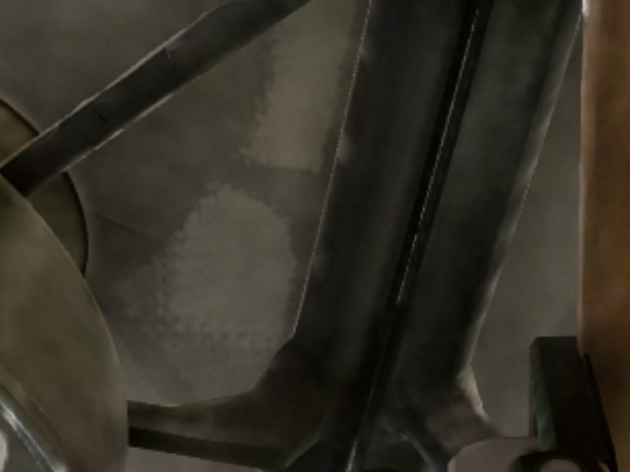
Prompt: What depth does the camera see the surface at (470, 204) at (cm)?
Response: 22.2 centimeters.

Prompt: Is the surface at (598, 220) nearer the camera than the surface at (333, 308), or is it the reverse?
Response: The surface at (598, 220).

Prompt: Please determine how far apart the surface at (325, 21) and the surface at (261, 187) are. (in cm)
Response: 4.3 centimeters.

